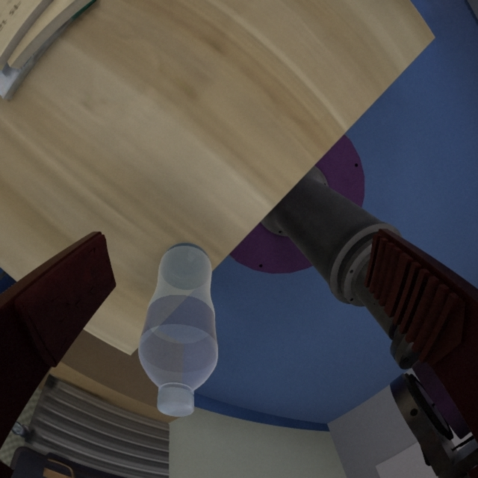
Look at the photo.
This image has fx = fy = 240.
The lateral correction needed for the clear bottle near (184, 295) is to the left.
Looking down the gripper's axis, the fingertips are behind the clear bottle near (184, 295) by 102 mm.
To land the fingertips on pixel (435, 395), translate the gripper 185 mm right, 152 mm down and 8 mm forward.
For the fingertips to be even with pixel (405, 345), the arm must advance 82 mm.
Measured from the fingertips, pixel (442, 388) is 240 mm away.
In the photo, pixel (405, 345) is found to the right of the gripper.
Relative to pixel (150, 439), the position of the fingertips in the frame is higher.
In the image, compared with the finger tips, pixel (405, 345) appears lower.
